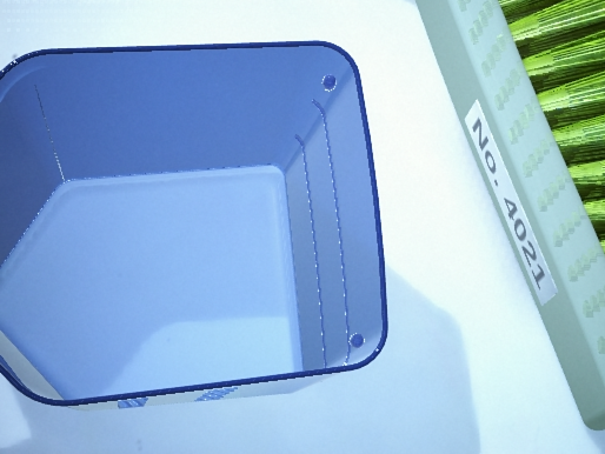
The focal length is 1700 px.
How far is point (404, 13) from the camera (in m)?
0.393
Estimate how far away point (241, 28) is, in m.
0.389
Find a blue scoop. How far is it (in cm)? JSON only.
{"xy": [150, 155], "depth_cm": 36.7}
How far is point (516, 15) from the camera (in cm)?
37.8
